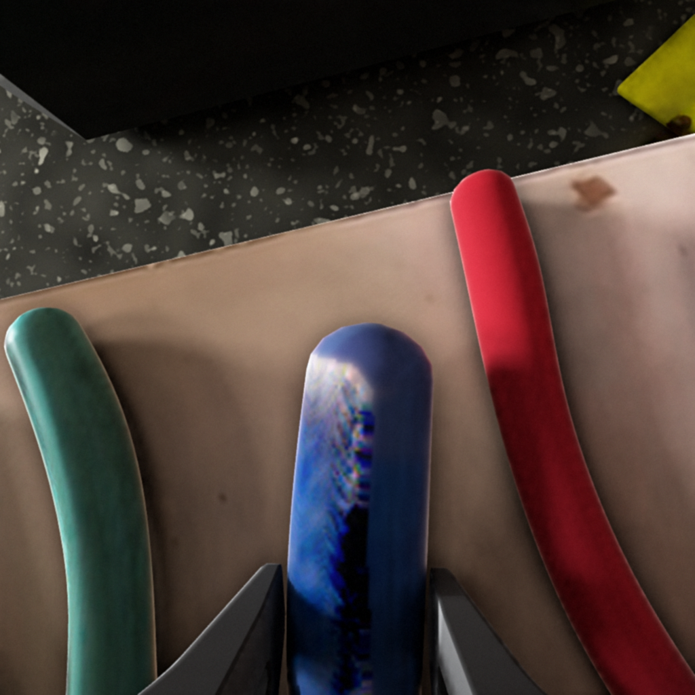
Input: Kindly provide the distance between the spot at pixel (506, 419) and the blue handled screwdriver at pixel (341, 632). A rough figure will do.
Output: Approximately 2 inches
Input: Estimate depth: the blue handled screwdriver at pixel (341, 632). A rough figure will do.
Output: Approximately 3 inches
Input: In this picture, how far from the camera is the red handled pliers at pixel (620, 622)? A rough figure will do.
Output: Approximately 4 inches
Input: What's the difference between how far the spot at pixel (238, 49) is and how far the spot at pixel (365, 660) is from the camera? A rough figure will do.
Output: Approximately 13 inches
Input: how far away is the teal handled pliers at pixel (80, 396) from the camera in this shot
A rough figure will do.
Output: Approximately 4 inches
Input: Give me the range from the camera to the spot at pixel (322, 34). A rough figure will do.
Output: Approximately 17 inches
